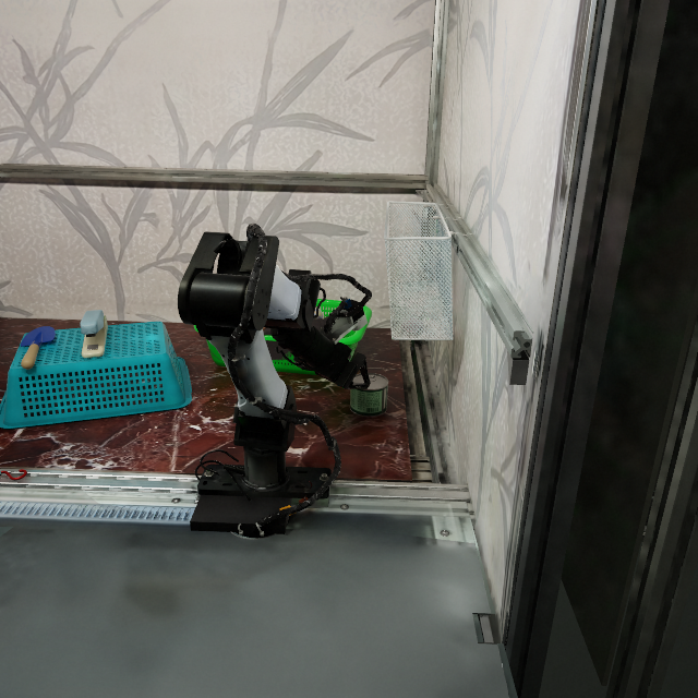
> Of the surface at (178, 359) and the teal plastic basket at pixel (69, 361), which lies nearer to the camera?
the teal plastic basket at pixel (69, 361)
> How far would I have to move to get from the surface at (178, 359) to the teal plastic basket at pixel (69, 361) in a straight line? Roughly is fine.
about 0.3 m
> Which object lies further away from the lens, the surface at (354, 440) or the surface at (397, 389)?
the surface at (397, 389)
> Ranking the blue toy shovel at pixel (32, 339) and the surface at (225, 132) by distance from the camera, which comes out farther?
the surface at (225, 132)
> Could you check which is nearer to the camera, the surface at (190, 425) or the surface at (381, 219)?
the surface at (190, 425)
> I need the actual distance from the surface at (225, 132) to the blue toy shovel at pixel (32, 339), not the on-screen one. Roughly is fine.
about 0.7 m
